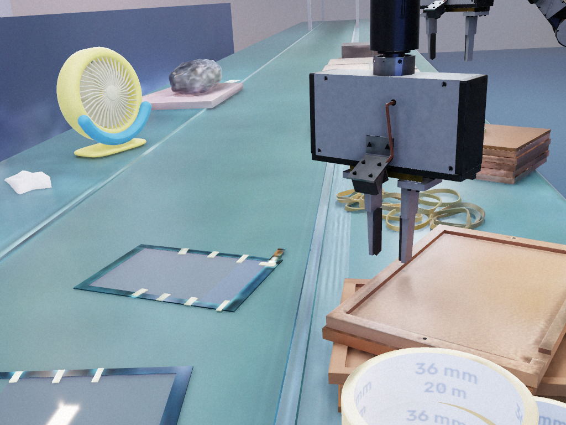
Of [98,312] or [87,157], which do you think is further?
[87,157]

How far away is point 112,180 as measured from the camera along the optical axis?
1214 mm

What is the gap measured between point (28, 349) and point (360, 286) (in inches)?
13.33

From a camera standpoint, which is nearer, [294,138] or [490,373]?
[490,373]

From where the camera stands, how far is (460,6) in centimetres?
106.7

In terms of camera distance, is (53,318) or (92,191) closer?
(53,318)

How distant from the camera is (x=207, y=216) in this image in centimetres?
97.5

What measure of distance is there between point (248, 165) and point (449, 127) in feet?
2.60

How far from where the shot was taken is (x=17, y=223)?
3.201 ft

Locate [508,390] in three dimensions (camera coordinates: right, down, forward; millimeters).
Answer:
(105, 83, 287)

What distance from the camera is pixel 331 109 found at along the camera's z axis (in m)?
0.57

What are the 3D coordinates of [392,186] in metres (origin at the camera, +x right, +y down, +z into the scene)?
(0.187, -0.045, 1.057)

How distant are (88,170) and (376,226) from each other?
84.9 cm

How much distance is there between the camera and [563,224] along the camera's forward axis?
2.779 feet

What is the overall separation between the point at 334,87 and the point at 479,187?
0.55 meters

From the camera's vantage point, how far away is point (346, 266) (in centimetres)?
75.5

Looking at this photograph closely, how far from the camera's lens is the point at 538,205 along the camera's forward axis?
3.034 ft

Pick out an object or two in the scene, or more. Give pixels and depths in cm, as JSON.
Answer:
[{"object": "tape roll", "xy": [384, 372], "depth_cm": 31.0}, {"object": "dark framed panel", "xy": [190, 269], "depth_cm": 78.1}, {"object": "flat board", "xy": [505, 140], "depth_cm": 106.4}]
